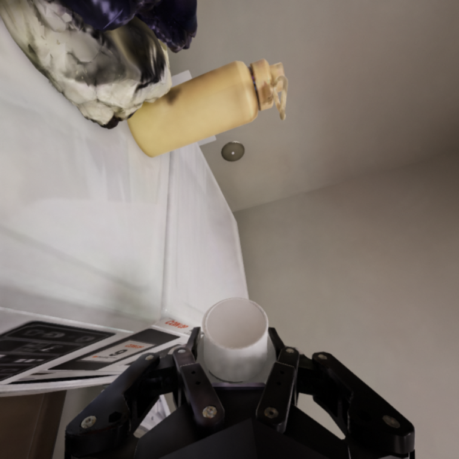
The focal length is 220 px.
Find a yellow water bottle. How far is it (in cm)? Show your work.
Position in the image: (165, 118)
Edges: (131, 133), (255, 86)
Size in pixels = √((255 − 131)² + (133 − 86)²) = 133 px
Real size ≈ 20.8 cm
Depth = focal length × real size / size in pixels = 220 × 20.8 / 133 = 34.4 cm
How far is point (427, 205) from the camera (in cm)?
107.1
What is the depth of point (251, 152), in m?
1.032
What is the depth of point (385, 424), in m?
0.089
